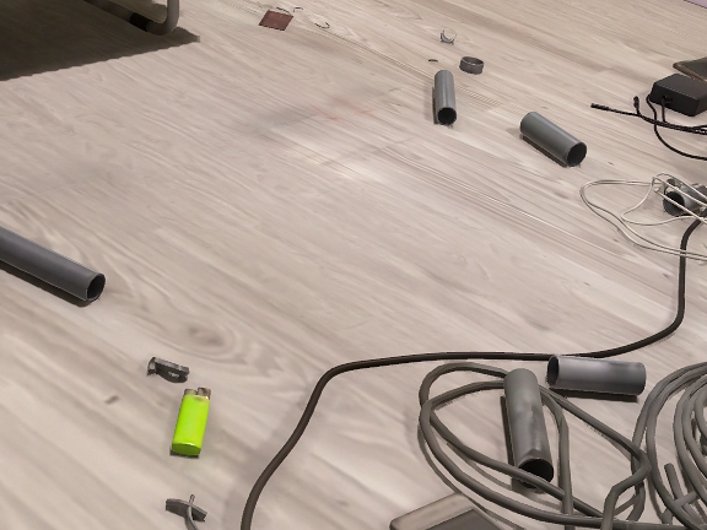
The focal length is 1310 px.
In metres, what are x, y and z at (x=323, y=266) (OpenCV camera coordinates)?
(-0.029, 0.002, 1.278)

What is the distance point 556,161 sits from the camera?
1.649 meters

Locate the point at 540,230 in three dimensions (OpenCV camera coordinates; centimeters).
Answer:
(20.9, -3.9, 145.5)

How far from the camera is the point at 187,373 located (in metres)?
1.058

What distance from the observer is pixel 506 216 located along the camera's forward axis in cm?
146.9

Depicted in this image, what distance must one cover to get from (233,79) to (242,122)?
0.139 metres

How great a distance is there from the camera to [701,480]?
3.489ft

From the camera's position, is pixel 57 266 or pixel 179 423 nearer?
pixel 179 423

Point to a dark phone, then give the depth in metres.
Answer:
[699,69], 2.109 metres

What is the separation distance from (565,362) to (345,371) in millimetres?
196

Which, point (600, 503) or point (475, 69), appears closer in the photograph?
point (600, 503)

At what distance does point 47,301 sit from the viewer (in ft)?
3.695

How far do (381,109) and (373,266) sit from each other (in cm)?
43.7

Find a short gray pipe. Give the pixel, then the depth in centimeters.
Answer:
(560, 140), 163.8 centimeters

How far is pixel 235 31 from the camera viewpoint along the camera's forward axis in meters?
1.843

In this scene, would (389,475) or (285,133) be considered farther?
(285,133)

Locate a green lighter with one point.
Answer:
[193, 414]

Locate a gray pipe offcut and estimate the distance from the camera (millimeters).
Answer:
[528,432], 1038 millimeters

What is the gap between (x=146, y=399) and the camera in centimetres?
102.8

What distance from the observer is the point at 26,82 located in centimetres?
153.4

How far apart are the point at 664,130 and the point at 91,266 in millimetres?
955
